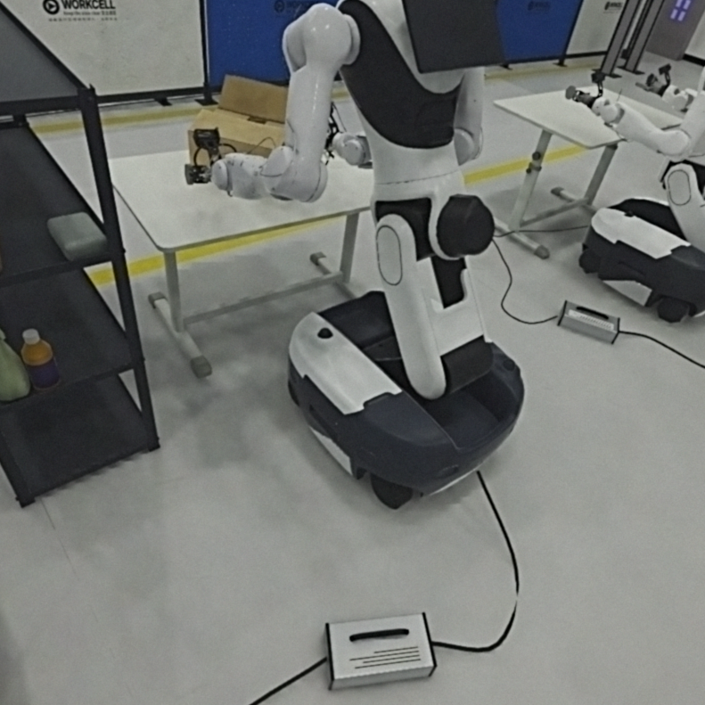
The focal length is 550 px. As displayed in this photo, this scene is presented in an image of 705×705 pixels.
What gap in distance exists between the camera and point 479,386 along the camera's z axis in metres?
1.716

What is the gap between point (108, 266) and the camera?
2.408 meters

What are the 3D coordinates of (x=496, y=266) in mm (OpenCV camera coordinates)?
(750, -449, 2811)

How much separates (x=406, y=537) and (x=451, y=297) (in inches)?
28.30

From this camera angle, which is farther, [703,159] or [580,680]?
[703,159]

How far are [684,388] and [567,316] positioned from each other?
555mm

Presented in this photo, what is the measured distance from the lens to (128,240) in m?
2.571

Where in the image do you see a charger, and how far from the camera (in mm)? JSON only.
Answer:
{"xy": [352, 659], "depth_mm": 1307}

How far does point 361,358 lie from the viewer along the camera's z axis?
5.371ft

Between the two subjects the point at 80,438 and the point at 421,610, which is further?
the point at 80,438

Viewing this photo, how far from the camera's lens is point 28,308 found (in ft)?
5.309

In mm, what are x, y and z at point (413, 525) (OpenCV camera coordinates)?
(186, 517, 1658)

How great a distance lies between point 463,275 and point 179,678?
1211 millimetres

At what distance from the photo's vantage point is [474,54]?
118.3cm

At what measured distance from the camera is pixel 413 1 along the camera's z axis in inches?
42.60

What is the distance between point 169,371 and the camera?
199.9 cm

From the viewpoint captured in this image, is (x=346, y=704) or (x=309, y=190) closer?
(x=309, y=190)

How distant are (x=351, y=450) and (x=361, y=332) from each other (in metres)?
0.502

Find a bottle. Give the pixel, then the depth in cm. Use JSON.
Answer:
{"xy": [46, 375], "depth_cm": 137.1}

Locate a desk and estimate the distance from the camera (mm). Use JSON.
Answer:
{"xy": [583, 134], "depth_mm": 2528}
